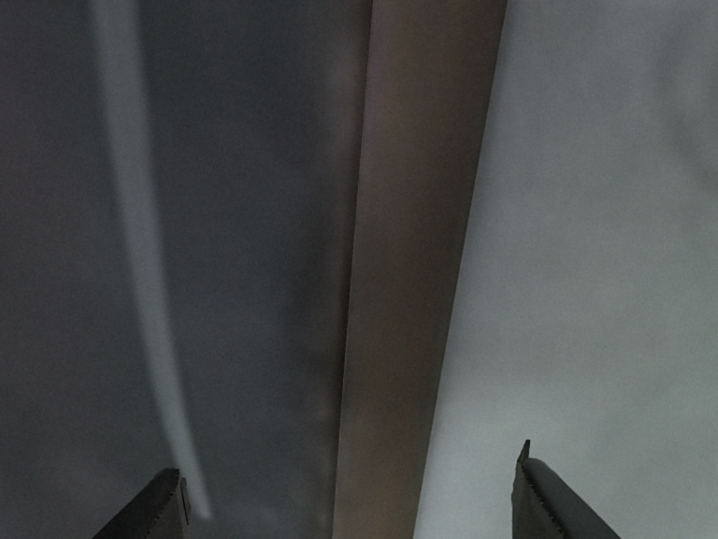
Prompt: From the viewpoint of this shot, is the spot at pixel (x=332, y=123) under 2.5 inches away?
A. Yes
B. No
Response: B

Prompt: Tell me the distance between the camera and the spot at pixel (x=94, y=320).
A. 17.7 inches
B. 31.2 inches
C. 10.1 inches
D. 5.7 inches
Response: D

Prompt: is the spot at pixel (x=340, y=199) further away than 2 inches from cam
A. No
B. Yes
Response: B

